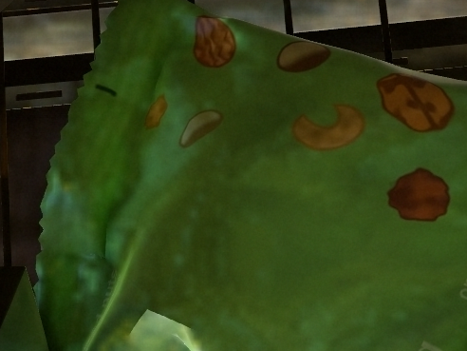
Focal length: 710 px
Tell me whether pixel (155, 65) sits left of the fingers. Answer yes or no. yes
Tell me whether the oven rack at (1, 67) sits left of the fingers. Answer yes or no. yes
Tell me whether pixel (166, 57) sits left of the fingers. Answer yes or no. yes
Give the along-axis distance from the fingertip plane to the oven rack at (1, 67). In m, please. approx. 0.03 m
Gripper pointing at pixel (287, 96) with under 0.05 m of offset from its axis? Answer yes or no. yes
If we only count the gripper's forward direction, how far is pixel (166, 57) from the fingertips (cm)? approx. 3 cm
